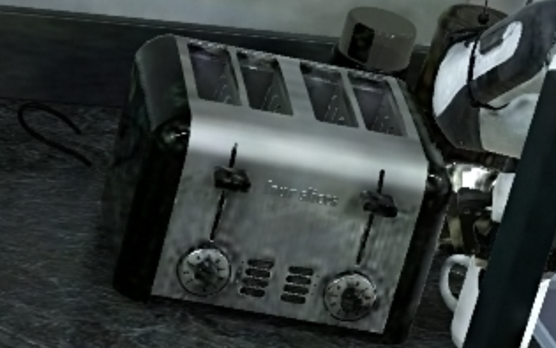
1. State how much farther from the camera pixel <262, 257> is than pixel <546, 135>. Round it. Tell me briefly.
By about 1.1m.
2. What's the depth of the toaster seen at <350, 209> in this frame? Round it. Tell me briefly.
It's 2.4m away.
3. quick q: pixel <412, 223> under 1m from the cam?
no
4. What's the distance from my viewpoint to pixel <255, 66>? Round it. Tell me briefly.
Estimated at 2.6m.
